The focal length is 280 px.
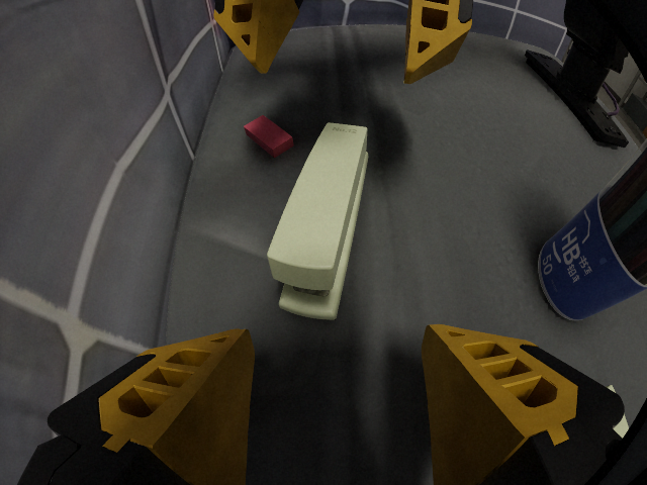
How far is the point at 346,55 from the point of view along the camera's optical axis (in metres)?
0.283

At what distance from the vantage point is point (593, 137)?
21.3 centimetres

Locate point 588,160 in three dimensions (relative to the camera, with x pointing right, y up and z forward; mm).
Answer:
(285, 89, 198)

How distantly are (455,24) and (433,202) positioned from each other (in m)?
0.116

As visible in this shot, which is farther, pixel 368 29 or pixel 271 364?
pixel 368 29

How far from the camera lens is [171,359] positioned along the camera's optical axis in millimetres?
64

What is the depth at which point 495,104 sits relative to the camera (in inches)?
9.21

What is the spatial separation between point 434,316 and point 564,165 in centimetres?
21.2

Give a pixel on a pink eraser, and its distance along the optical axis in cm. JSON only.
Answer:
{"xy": [268, 141], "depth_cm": 19.9}

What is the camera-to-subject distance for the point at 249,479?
106mm

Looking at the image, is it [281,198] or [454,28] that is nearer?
[454,28]

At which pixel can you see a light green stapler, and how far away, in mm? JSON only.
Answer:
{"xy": [322, 195], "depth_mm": 126}

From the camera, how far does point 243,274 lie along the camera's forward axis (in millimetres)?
161

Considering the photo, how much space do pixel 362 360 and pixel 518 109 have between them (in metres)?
0.297

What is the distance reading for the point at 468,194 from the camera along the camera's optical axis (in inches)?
7.09

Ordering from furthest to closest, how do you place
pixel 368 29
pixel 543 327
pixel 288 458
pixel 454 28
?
1. pixel 368 29
2. pixel 543 327
3. pixel 288 458
4. pixel 454 28

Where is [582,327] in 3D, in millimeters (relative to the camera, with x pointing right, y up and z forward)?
(176, -58, 128)

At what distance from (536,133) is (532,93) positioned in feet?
0.325

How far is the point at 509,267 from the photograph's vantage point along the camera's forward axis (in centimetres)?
15.3
